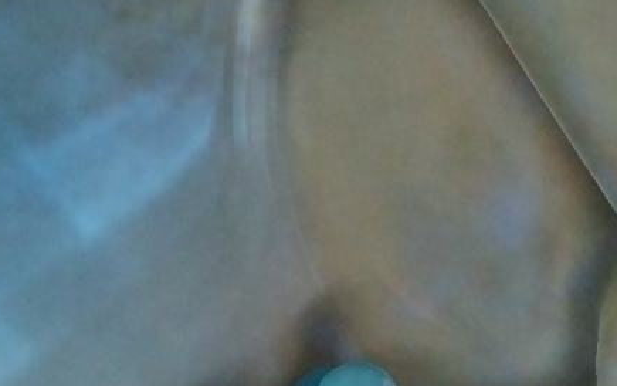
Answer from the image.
Of pixel (595, 165) and pixel (282, 85), which one is farther from the camera? Reply in plain English. I think pixel (282, 85).
Can you tell how far pixel (446, 43) is from the camera? Reply in plain English. It's about 3.3 in away.
From where the camera is, is pixel (563, 84) the more distant one compared to pixel (185, 23)? Write 1 for yes and 0 for no. 0
Pixel (359, 146) — depth? Reply in plain English. Pixel (359, 146) sits about 4.2 in away.
Any idea how far pixel (595, 165) is from pixel (359, 146)? Reply in plain English. It comes to 1.9 in.
